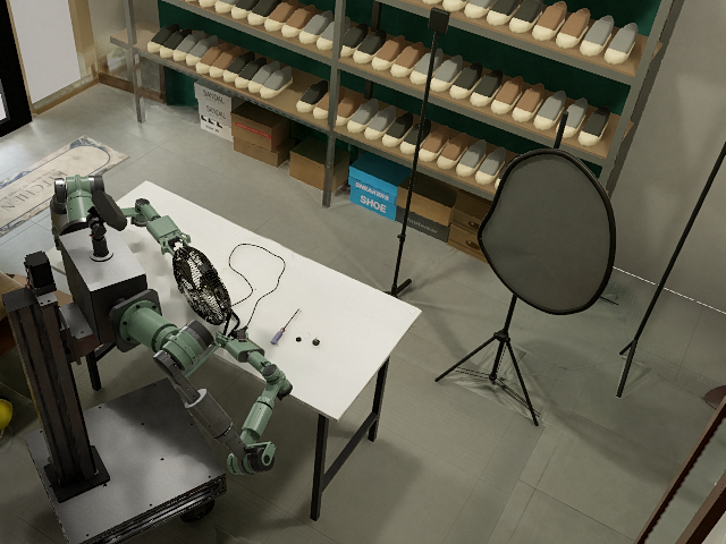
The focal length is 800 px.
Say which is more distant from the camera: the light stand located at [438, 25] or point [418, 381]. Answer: point [418, 381]
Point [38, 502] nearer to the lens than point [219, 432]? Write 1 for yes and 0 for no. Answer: 0
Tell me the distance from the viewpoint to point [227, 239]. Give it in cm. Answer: 325
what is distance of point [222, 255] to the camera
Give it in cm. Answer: 318
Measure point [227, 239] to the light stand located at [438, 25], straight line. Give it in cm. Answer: 121
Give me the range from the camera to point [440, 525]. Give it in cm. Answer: 329
